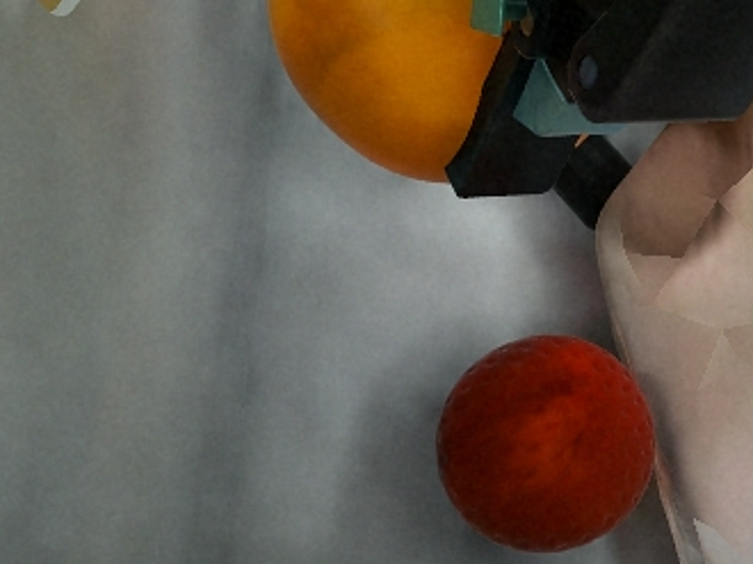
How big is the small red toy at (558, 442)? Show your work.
Real size ~ 4.4 cm
Endpoints: (436, 442), (654, 442)
Size in pixels = 654 - 436 = 218 px
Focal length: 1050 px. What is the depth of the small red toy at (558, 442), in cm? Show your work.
Depth = focal length * real size / size in pixels = 1050 * 4.4 / 218 = 21.2 cm
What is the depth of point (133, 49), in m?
0.200
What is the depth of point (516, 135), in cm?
19.2
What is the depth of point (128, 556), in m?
0.190
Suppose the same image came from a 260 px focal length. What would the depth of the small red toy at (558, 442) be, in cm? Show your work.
Depth = focal length * real size / size in pixels = 260 * 4.4 / 218 = 5.2 cm
